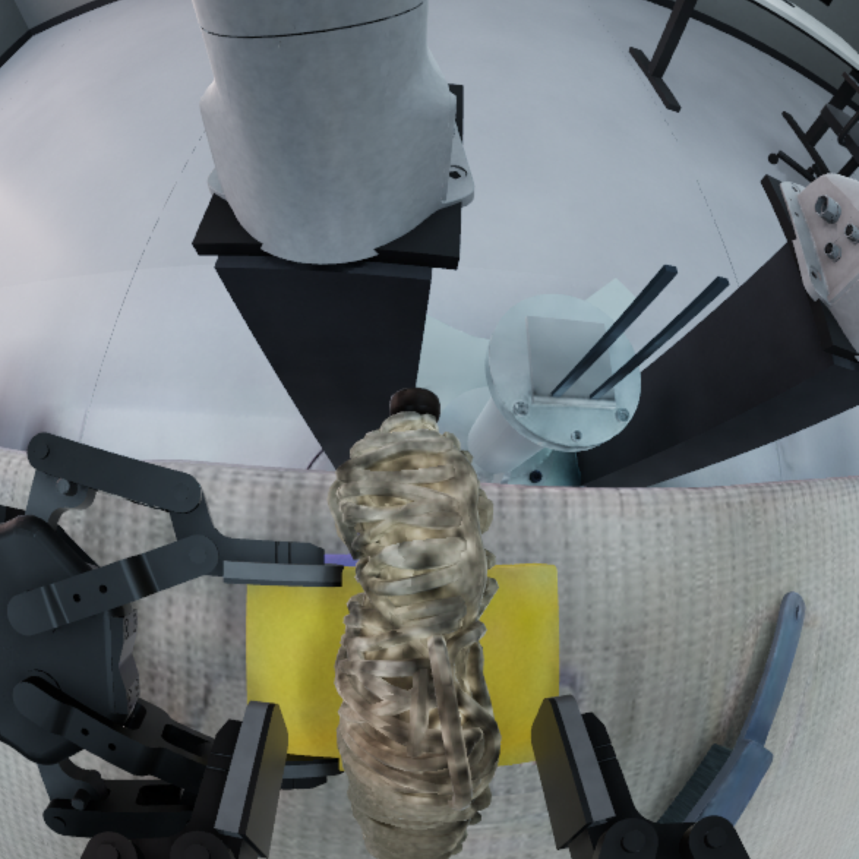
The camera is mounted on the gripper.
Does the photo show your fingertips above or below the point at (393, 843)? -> above
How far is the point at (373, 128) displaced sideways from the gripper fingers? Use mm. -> left by 13 mm
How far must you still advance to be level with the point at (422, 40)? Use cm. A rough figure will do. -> approximately 15 cm
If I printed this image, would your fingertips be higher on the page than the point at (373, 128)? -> no
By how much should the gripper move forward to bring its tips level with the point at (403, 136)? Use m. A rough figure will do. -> approximately 0.17 m
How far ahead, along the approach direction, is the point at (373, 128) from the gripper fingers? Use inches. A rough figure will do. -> approximately 6 in
